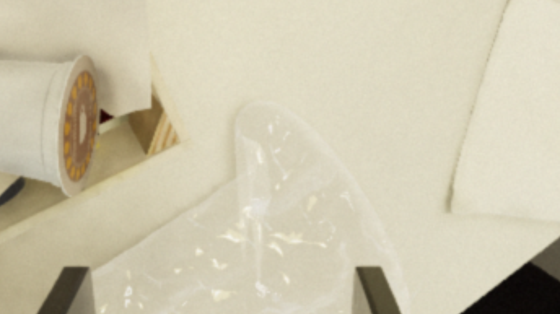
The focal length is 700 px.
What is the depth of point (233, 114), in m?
0.338
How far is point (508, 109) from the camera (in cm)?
38.1
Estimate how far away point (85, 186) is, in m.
0.270
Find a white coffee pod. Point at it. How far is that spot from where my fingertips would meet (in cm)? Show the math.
Where the fingertips would meet: at (225, 285), depth ≈ 19.3 cm
White coffee pod: at (25, 101), depth ≈ 23.1 cm
Ahead = object depth - fingertip depth = 23.1 - 19.3 = 3.8 cm
Right of the fingertips ≈ -6.8 cm
Down from the fingertips ≈ -5.9 cm
Total distance = √(ahead² + right² + down²) = √(3.8² + (-6.8)² + (-5.9)²) = 9.8 cm
